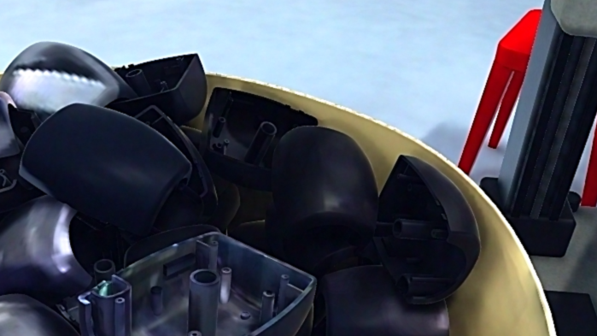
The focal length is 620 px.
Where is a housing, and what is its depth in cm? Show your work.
Position in the image: (73, 164)
Edge pixels: (36, 129), (168, 195)
Size in the image = √((168 − 36)² + (195 − 129)²) = 148 px
Physical size ≈ 12.1 cm
Distance = focal length × physical size / size in the image = 620 × 12.1 / 148 = 50.7 cm
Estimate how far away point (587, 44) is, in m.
0.889
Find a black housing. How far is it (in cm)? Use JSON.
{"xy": [196, 306], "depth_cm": 38.4}
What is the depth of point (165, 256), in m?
0.419
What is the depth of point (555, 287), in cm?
108.2
